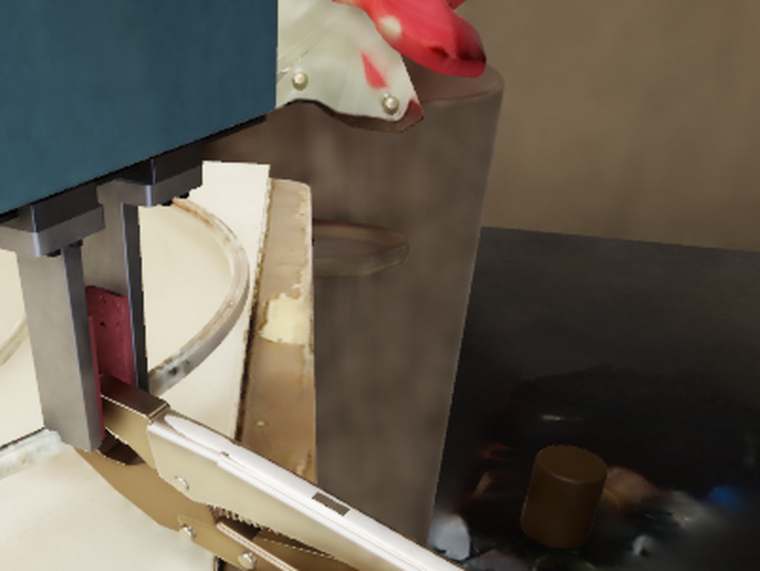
Side to side, the width of the small brown cylinder seen at (x=562, y=509) is about 3.5 inches.
The length of the small brown cylinder seen at (x=562, y=509) is about 5.1 inches.
In this photo, of the small brown cylinder seen at (x=562, y=509) and the locking pliers seen at (x=265, y=515), the more distant one is the small brown cylinder.
